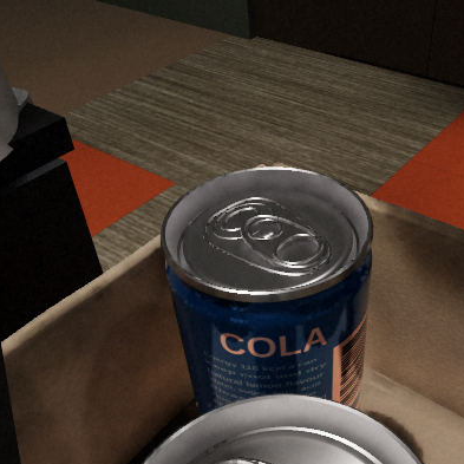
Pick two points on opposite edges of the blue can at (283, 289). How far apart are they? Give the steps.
Real size ≈ 4.7 cm
Edges: (171, 293), (370, 286)
Size in pixels = √((370 - 171)² + (293 - 286)²) = 199 px
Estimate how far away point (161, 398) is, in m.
0.246
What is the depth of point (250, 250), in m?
0.141
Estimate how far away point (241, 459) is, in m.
0.097
